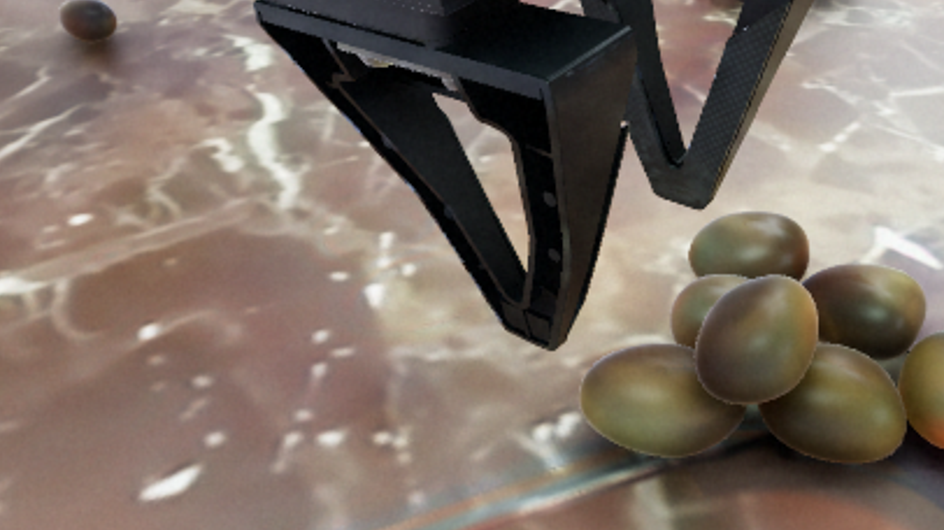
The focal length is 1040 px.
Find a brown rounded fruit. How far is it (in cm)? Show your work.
Location: (663, 387)
Edge pixels: (610, 353), (703, 450)
Apparent span = √((703 - 610)² + (450 - 353)²) = 134 px
True span ≈ 3.6 cm
Distance from the camera = focal length × true span / apparent span = 1040 × 3.6 / 134 = 27.9 cm
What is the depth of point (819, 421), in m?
0.265
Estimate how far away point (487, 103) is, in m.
0.158
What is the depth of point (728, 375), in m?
0.260
